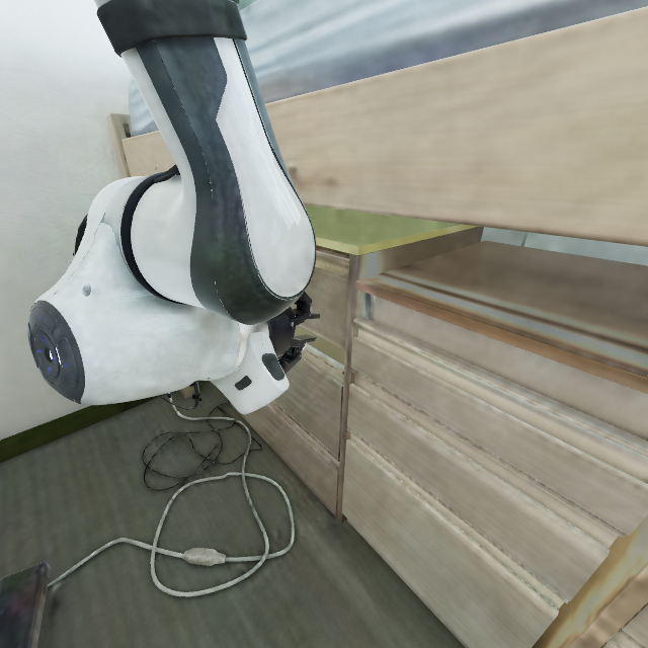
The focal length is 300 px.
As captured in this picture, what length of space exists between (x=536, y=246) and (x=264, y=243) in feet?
5.17

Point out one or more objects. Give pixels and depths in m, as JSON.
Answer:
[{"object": "white power cable", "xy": [196, 554], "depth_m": 0.716}, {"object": "drawer", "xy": [285, 441], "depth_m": 0.923}]

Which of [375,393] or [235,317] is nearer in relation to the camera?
[235,317]

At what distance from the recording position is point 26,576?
60.7 centimetres

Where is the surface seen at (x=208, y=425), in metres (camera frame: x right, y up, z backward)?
(-0.429, -0.377, -1.108)

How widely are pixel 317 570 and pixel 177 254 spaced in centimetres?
82.7

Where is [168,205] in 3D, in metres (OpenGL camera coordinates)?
(-0.094, 0.072, -0.182)

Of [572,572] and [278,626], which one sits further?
[278,626]

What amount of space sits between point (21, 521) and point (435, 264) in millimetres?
1216

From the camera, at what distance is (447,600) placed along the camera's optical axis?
56.4 centimetres

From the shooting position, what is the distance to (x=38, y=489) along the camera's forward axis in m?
0.87

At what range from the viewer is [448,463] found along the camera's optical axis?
0.46m

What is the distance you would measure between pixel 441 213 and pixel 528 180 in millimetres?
62

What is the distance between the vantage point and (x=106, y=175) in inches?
35.73

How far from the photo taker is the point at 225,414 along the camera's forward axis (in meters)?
1.16

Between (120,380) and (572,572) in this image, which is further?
(572,572)

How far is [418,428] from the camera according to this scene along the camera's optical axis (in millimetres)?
488

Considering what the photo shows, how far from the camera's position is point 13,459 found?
0.96 m
